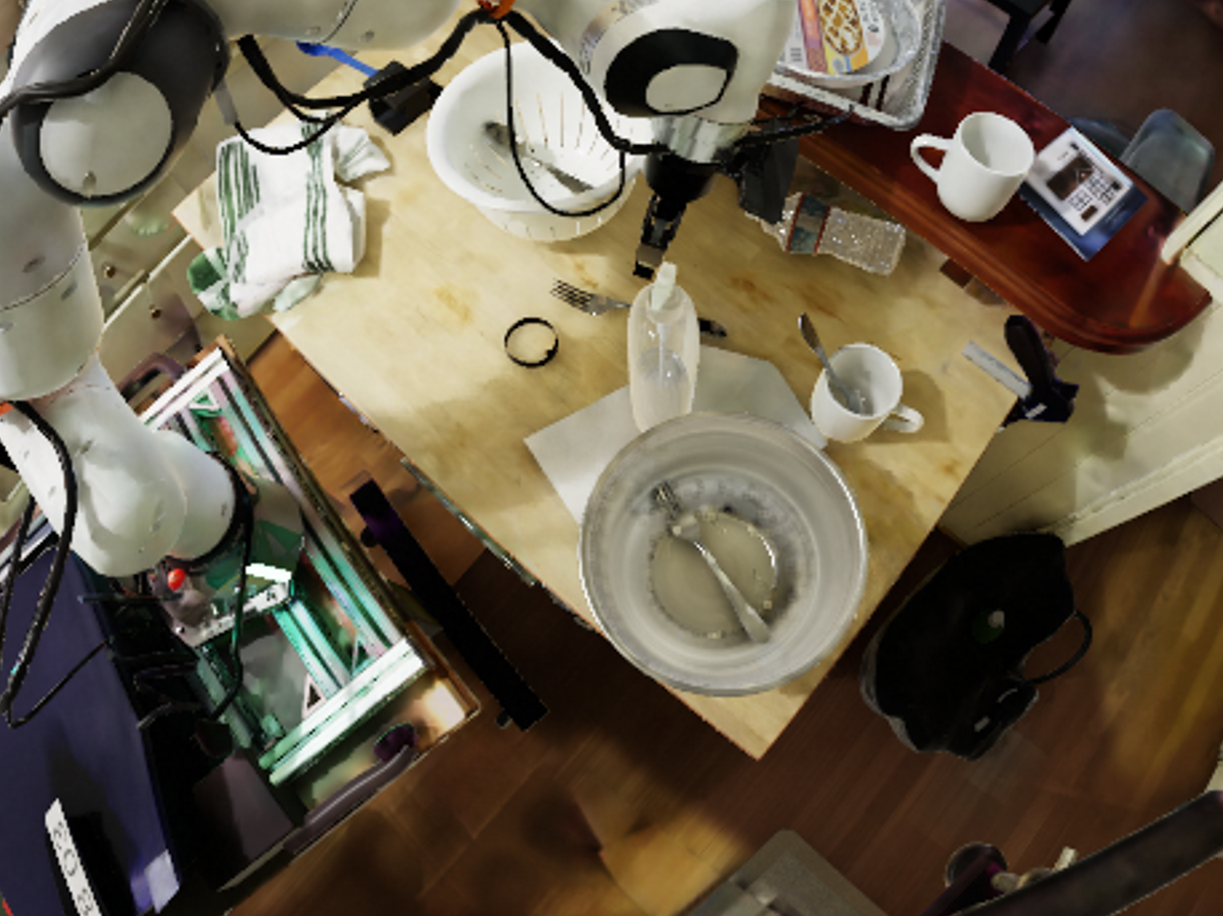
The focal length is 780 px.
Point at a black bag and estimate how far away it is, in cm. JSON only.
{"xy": [951, 631], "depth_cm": 144.0}
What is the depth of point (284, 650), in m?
0.810
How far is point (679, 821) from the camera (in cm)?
153.2
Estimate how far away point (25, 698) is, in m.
0.612
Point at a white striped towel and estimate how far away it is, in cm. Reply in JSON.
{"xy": [260, 260], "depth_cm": 84.7}
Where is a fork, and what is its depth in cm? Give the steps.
Position in the image: (682, 530)
Endpoints: (657, 486), (766, 643)
Span in the image = √((766 - 657)² + (643 - 486)²) = 191 px
Actual span ≈ 19.2 cm
Distance from the camera = focal length · actual span / span in the image = 780 · 19.2 / 191 = 78.4 cm
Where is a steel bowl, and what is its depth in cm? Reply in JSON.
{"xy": [735, 482], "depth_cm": 80.2}
